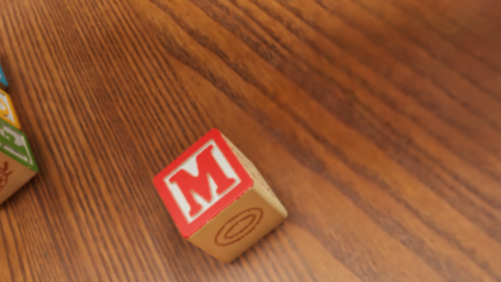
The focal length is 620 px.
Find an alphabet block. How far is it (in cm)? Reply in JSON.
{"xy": [213, 188], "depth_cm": 20.6}
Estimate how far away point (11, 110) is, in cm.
31.9
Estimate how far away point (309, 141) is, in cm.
23.0
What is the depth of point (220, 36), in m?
0.27
